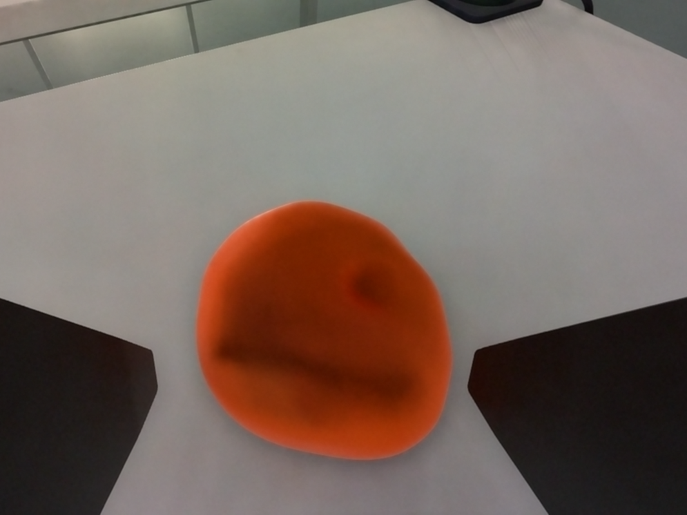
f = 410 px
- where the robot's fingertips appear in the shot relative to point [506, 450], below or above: above
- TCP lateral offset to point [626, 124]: right by 18 cm
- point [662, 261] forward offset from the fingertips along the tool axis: 8 cm
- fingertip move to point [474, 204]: right by 8 cm / up by 1 cm / forward by 11 cm
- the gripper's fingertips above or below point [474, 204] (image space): below
